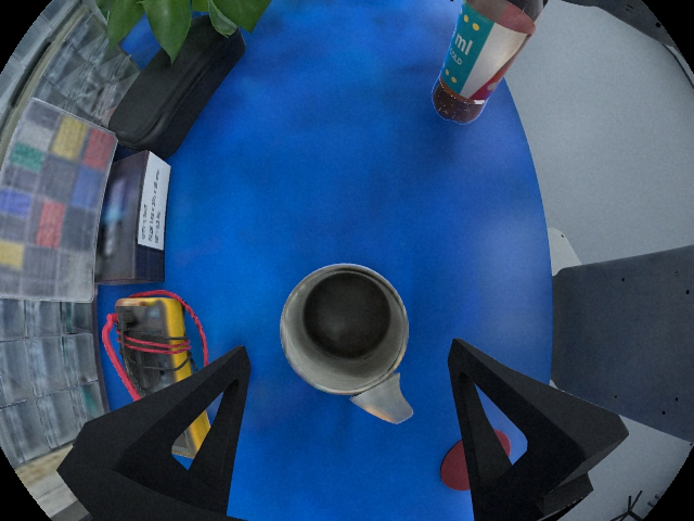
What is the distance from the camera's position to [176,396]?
60 millimetres

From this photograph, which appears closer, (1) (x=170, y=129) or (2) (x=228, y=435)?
(2) (x=228, y=435)

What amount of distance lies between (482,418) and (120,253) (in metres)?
0.312

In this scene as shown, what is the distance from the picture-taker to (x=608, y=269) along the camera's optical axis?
0.693 feet

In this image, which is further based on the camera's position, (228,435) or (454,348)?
(454,348)

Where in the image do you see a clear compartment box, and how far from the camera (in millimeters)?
(61, 220), 158 millimeters

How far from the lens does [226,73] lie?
278mm

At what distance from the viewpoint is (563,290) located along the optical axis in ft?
0.982

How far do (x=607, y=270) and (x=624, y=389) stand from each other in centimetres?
14.1

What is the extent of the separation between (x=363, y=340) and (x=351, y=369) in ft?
0.159

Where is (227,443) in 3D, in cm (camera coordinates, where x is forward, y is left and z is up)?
(8.0, 4.6, -6.9)

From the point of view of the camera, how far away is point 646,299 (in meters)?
0.151

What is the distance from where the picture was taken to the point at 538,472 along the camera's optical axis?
4.0 centimetres

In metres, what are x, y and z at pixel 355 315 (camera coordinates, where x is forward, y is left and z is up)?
(0.240, -0.007, -0.049)

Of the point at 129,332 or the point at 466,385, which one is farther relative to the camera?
the point at 129,332

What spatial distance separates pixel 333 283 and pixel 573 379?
354 mm

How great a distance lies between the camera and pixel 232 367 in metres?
0.093

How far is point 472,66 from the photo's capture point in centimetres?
17.6
